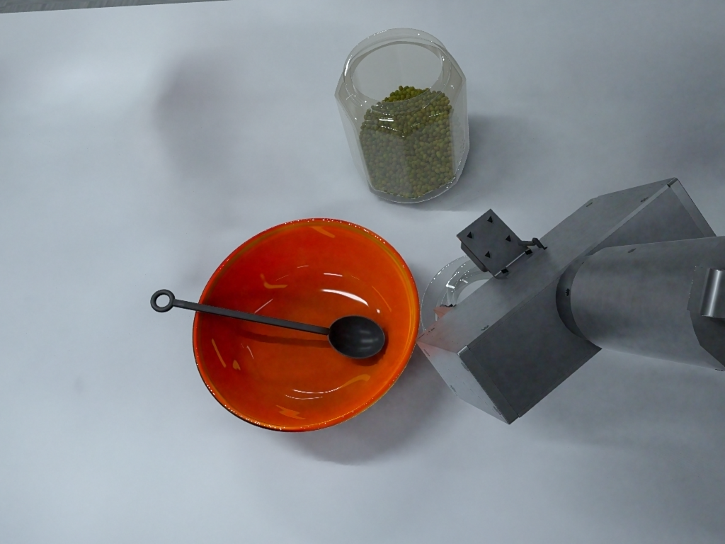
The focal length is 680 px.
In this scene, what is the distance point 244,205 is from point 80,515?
342 millimetres

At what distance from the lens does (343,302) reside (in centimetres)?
64.6

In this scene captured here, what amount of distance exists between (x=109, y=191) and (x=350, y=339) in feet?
1.171

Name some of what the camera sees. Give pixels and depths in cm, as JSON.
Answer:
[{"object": "black scoop", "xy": [344, 338], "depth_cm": 62.0}]

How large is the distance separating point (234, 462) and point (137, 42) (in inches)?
23.04

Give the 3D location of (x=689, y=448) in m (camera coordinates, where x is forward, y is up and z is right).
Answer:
(0.546, -0.142, 0.264)

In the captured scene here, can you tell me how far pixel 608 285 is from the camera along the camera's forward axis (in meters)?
0.276

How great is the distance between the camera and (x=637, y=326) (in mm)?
257

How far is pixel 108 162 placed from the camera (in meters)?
0.801

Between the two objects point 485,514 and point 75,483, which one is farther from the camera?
point 75,483

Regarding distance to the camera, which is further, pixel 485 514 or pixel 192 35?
pixel 192 35

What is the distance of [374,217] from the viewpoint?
702mm

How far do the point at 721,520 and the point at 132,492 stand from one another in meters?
0.488

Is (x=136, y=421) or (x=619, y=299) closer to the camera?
(x=619, y=299)

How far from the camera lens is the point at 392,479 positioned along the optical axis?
0.573 metres

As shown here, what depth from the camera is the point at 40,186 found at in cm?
80.1

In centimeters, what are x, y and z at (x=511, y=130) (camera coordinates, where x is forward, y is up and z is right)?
(72.5, 15.1, 16.0)

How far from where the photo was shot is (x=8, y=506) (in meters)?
0.619
